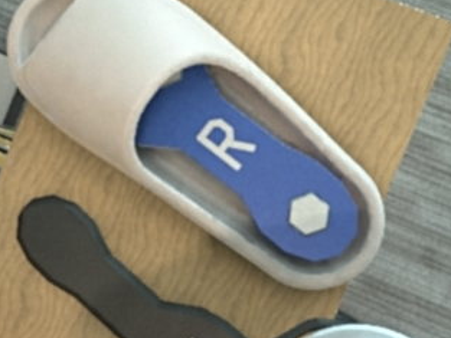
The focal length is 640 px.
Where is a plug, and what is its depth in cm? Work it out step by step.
Position in the image: (314, 217)
Edge pixels: (288, 222), (328, 206)
Size in pixels = sqrt((328 - 288)^2 + (222 - 206)^2) = 43 px
True size: about 2.4 cm
Distance = focal length * true size / size in pixels = 640 * 2.4 / 43 = 35.7 cm
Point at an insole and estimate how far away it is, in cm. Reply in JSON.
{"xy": [248, 148], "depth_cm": 37.3}
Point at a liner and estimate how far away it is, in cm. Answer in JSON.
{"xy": [58, 238], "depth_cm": 42.1}
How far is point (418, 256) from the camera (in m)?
1.13
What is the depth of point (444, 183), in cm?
113.1
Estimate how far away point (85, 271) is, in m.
0.42
